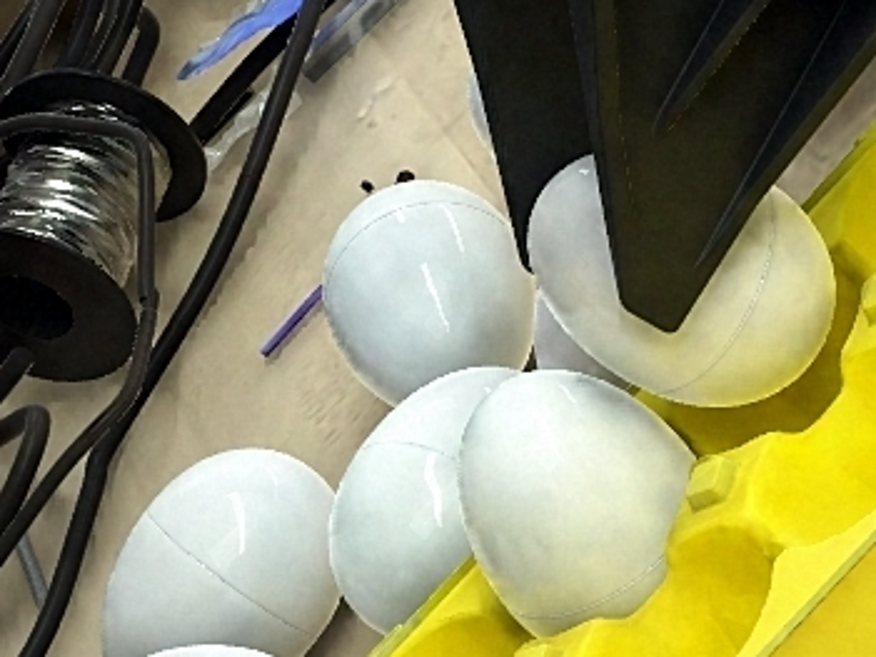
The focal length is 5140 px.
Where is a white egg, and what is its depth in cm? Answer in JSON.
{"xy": [557, 550], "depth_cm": 93.8}
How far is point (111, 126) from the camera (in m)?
1.237
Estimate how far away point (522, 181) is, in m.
0.960
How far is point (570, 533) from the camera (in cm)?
93.7
